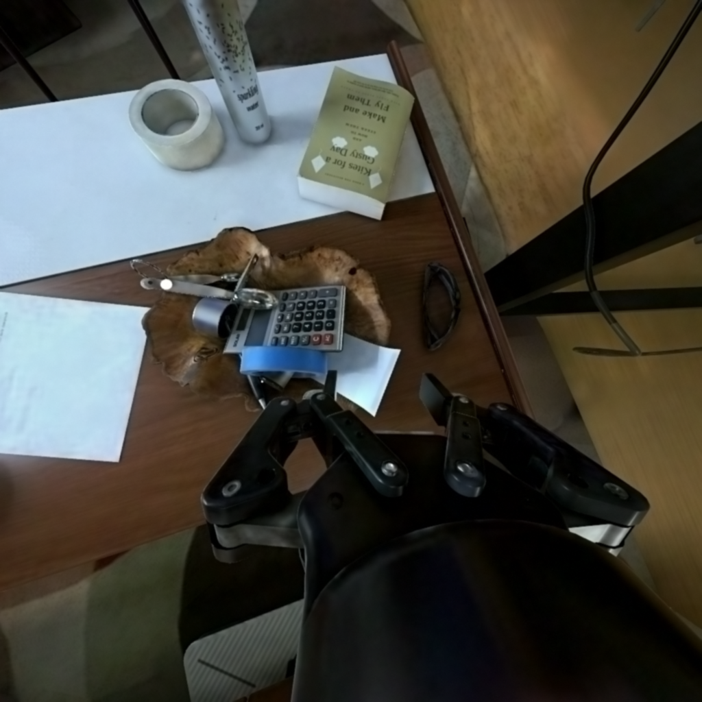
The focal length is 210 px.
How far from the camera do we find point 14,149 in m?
0.32

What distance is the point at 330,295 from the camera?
0.27 metres

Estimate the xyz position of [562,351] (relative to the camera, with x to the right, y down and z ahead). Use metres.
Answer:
(0.793, 0.001, 0.782)

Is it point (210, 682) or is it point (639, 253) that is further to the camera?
point (210, 682)

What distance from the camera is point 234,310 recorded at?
0.29 m

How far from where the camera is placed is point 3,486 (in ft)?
0.89

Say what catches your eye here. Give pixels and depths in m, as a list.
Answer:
- whitish tape roll (162, 95): 0.314 m
- long black cable (634, 350): 0.246 m
- metal measuring spoons (176, 286): 0.246 m
- silver can (227, 43): 0.243 m
- sunglasses (434, 267): 0.314 m
- blue tape roll (257, 364): 0.205 m

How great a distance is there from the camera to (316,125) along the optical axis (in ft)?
1.06

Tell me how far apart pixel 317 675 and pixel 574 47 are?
79.58 inches

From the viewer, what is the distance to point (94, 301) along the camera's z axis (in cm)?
30.6

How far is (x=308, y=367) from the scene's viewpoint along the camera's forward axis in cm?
21.7

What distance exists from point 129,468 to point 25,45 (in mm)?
1640

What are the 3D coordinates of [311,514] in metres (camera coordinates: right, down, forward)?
(-0.011, 0.047, 0.060)

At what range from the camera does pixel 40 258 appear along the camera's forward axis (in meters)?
0.31

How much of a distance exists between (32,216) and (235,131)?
33.1 centimetres

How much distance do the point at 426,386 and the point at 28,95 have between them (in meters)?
1.70

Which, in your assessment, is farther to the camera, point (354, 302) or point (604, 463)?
point (604, 463)
